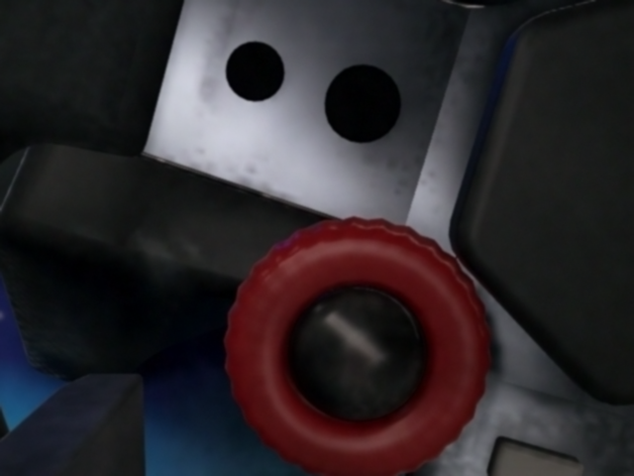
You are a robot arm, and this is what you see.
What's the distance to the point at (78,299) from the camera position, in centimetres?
approx. 19.1 cm
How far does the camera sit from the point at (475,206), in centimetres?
approx. 10.3 cm
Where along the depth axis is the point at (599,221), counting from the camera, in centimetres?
approx. 10.3 cm
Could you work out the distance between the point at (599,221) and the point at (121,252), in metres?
approx. 0.116 m
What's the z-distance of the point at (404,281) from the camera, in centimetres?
approx. 10.0 cm
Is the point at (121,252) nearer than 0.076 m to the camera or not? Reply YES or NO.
NO
